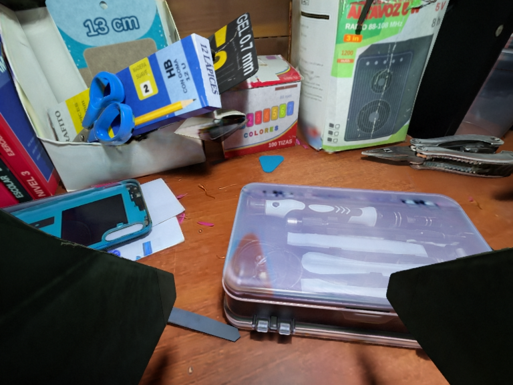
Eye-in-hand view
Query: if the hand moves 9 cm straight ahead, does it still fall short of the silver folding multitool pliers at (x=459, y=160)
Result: Yes
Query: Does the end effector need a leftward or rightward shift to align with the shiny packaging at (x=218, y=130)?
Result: left
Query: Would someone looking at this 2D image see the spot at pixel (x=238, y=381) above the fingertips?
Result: No
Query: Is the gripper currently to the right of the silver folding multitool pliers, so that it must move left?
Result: No
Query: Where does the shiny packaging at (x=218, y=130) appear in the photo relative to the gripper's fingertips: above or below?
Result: Above
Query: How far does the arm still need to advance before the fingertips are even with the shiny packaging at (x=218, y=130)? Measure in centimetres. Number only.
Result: 15.6
